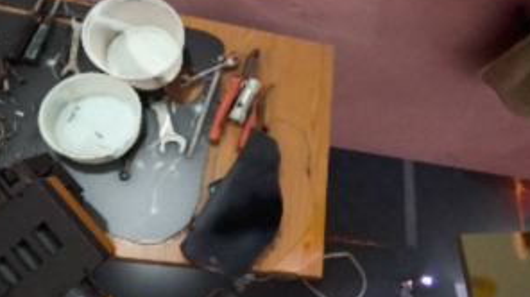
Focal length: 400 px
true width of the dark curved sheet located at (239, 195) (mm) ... 121
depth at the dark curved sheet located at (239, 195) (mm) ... 626
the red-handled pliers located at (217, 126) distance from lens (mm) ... 694
